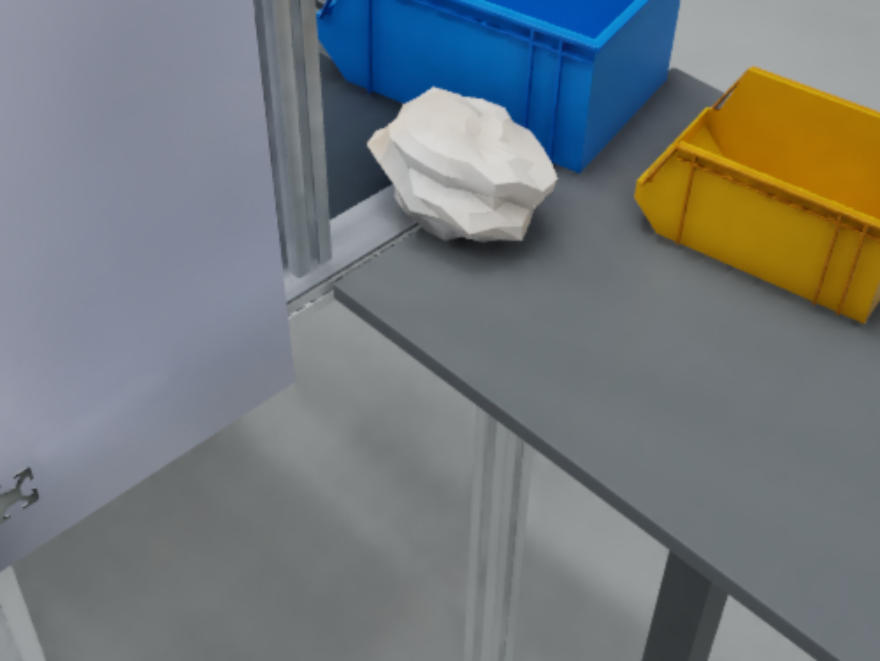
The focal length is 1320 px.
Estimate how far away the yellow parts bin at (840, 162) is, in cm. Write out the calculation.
True span ≈ 13.2 cm
Opposite edges: (751, 274), (828, 93)
Span in pixels = √((828 - 751)² + (274 - 93)²) = 197 px
Distance = focal length × true span / span in pixels = 1320 × 13.2 / 197 = 88.4 cm
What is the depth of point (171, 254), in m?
0.737
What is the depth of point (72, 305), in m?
0.704
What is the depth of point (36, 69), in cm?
60.8
